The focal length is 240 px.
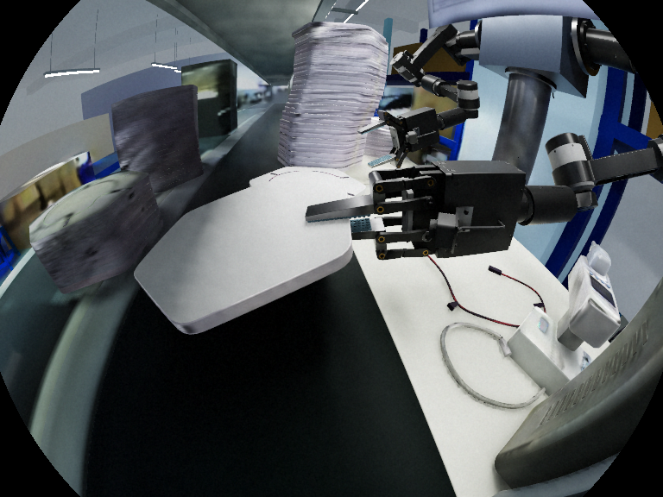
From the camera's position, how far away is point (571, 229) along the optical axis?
780 millimetres

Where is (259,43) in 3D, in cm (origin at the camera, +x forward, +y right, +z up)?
(82.9, -34.1, 96.9)

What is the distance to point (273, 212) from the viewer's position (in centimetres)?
25.9

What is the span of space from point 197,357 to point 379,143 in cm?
82.9

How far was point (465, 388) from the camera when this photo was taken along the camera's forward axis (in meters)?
0.178

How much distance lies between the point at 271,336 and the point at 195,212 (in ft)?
0.691

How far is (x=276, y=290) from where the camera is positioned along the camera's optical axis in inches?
6.46

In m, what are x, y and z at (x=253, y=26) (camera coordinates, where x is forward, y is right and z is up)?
(0.568, -0.273, 0.777)

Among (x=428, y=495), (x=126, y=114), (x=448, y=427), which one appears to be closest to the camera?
(x=428, y=495)

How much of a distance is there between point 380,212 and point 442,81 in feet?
2.356

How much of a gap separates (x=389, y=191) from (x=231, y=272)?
146 millimetres

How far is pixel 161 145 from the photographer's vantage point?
18.03 inches

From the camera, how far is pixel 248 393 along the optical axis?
0.175 m

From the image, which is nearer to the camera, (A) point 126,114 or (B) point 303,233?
(B) point 303,233

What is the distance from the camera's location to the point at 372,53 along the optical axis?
45.8 centimetres

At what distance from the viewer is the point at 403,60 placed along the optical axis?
2.221ft

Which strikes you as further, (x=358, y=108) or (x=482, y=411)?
(x=358, y=108)

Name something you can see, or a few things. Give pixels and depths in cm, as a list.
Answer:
- looped cord [462,324]: 24.1 cm
